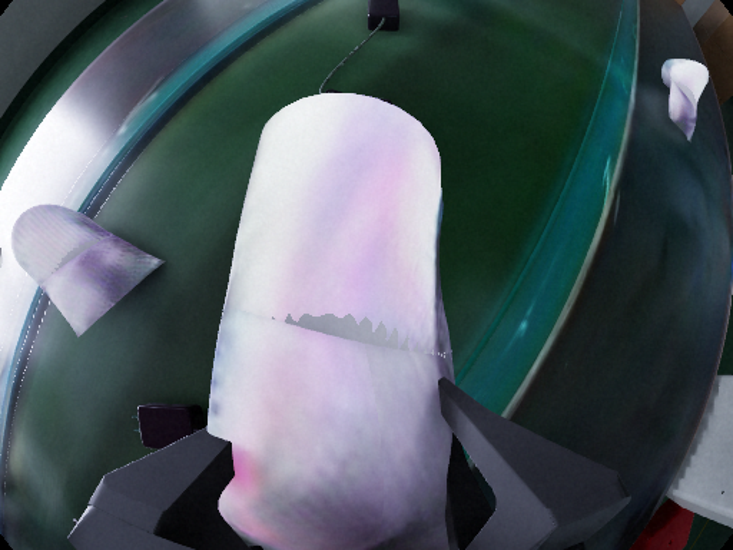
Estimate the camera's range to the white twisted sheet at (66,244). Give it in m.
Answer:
About 0.192 metres.
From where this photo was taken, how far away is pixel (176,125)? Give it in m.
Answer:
About 0.275 metres.
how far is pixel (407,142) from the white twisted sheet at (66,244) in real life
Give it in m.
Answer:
About 0.318 metres.
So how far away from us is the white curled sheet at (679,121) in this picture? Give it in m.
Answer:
About 0.254 metres.
